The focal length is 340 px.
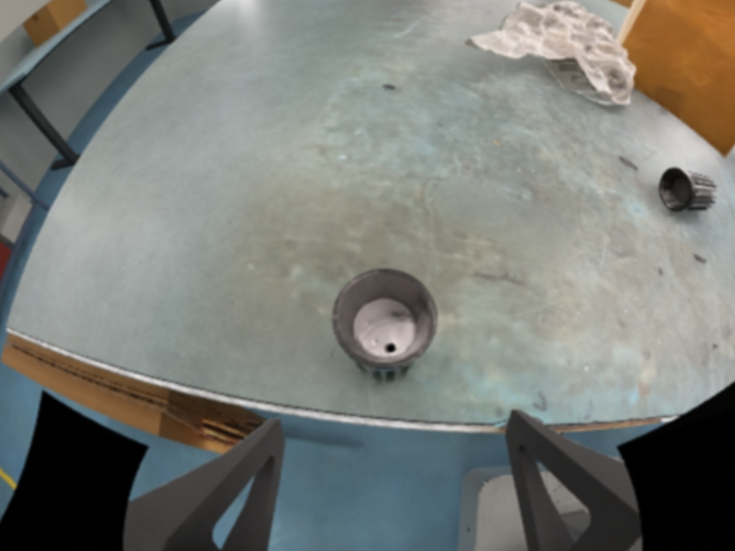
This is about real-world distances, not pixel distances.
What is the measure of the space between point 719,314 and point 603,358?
0.620ft

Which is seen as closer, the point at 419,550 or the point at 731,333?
the point at 731,333

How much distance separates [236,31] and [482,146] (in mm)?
498

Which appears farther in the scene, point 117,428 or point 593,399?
point 117,428

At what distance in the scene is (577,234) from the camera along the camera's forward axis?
257mm

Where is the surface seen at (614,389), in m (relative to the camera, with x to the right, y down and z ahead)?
(0.189, 0.085, 0.199)

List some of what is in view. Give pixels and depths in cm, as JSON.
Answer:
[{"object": "cardboard box", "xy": [664, 53], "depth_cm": 28.8}]

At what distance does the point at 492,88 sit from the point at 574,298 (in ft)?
0.89

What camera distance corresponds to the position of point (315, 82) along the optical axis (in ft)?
1.18

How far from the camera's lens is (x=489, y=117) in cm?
32.2

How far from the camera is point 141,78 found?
434 mm

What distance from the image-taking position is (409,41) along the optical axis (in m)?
0.40

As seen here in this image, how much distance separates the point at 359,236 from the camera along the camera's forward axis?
26.3 cm

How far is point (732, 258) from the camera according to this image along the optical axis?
240 millimetres

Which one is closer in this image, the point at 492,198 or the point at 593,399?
the point at 593,399

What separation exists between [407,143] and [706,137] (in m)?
0.54

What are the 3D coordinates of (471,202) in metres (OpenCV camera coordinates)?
(0.088, -0.063, 0.273)

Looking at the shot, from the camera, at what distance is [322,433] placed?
96.6cm
